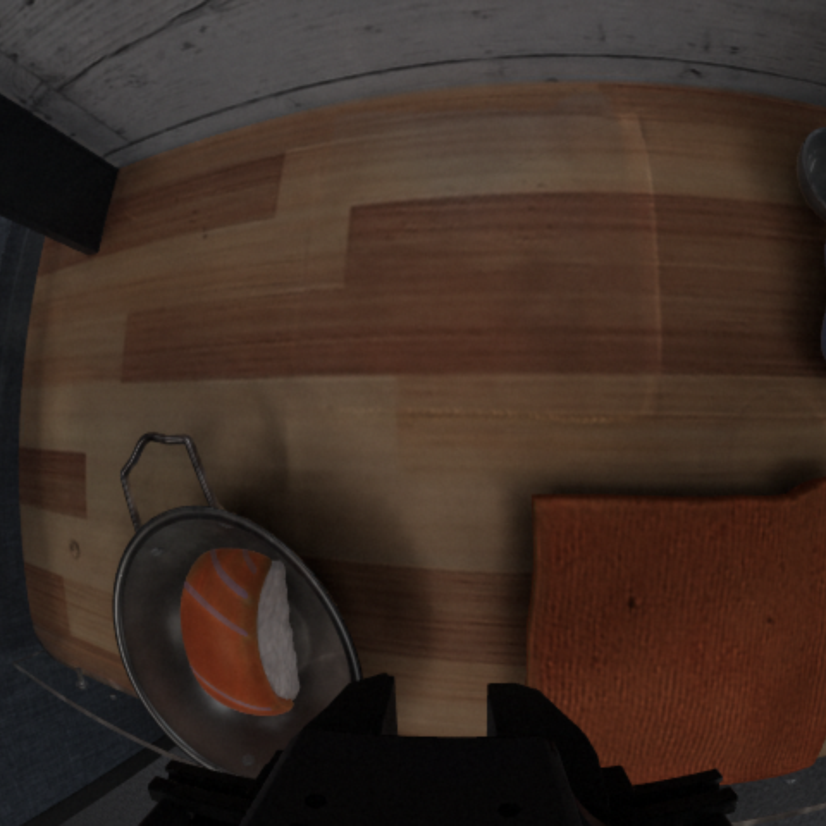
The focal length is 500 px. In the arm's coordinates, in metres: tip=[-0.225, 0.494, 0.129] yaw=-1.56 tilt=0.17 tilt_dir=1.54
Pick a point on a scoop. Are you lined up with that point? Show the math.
Scoop: at (825, 162)
Spot straight below the gripper: (469, 656)
Error right in the picture ≈ 0.128 m
Error up in the picture ≈ 0.163 m
Picture right, in the arm's axes = (cos(yaw), sin(yaw)) = (cos(-1.56), sin(-1.56)) = (0.011, -1.000)
Picture up, in the arm's axes = (-sin(yaw), cos(yaw)) = (1.000, 0.011)
Move = error right × picture right + error up × picture up = 0.128 × (0.011, -1.000) + 0.163 × (1.000, 0.011) = (0.164, -0.126) m
Target = tip + move = (-0.225, 0.494) + (0.164, -0.126) = (-0.061, 0.368) m
Length of the move = √(0.164² + (-0.126)²) = 0.207 m
Lined up (within 0.02 m)? 0.207 ≥ 0.02, so no
